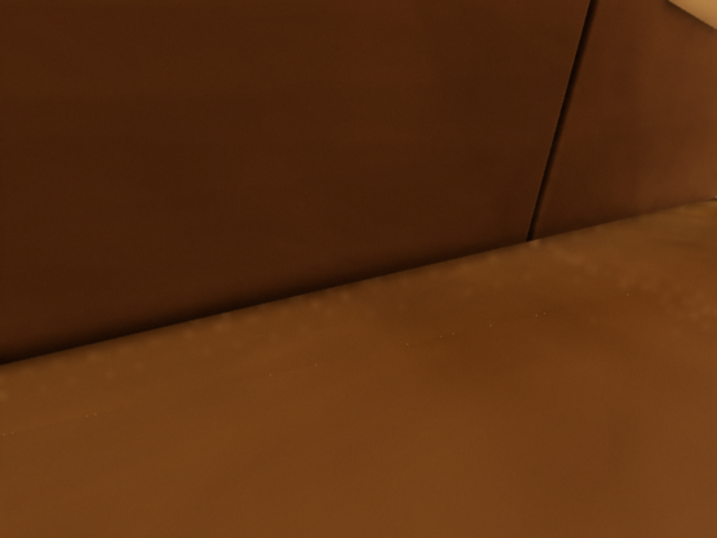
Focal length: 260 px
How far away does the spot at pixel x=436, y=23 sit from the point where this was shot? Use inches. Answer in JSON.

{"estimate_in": 2.8}

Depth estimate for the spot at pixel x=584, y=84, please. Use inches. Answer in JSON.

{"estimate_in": 4.2}

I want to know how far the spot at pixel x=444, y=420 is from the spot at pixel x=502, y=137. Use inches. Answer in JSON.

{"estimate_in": 3.9}

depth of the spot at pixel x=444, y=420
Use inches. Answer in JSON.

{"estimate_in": 1.7}

